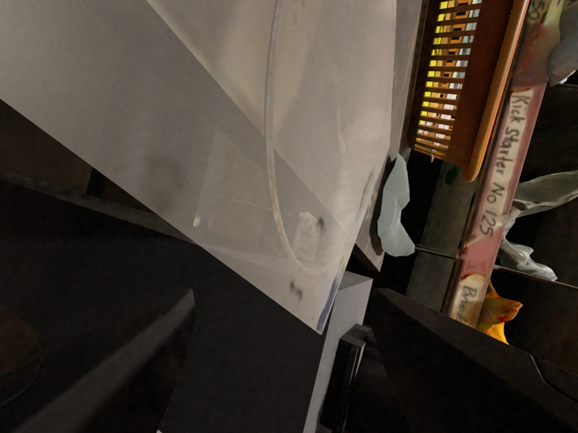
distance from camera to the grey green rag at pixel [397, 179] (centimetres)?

21.7

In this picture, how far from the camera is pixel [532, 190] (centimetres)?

37.7

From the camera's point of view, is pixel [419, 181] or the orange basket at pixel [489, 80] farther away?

pixel [419, 181]

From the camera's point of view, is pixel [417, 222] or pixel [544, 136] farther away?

pixel [417, 222]

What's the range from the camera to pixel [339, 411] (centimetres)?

19.9

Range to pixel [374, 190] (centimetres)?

20.2

